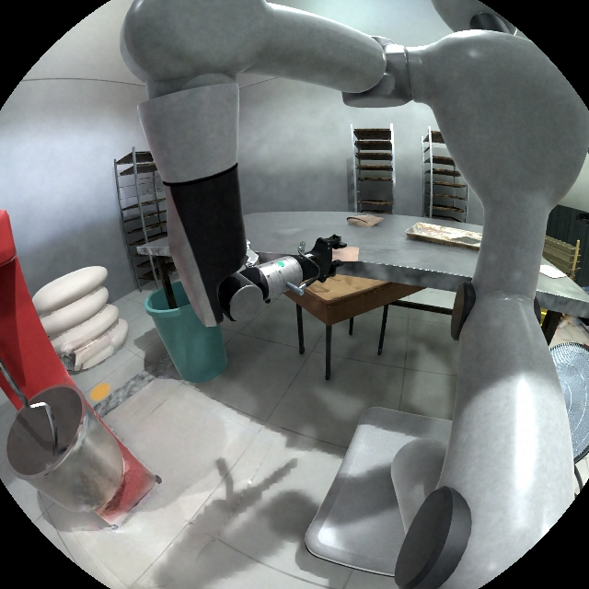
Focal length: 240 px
the stained baking tray seen at (x=421, y=231) depth from viewpoint (cm) = 86
the spot at pixel (x=351, y=35) camera range (cm) = 15
d(the stained baking tray seen at (x=421, y=231), the spot at pixel (x=125, y=398)) (cm) = 182
the spot at pixel (x=312, y=266) z-depth (cm) = 44
the spot at pixel (x=331, y=29) camera depth (cm) = 13
the spot at pixel (x=125, y=398) depth (from camera) (cm) = 112
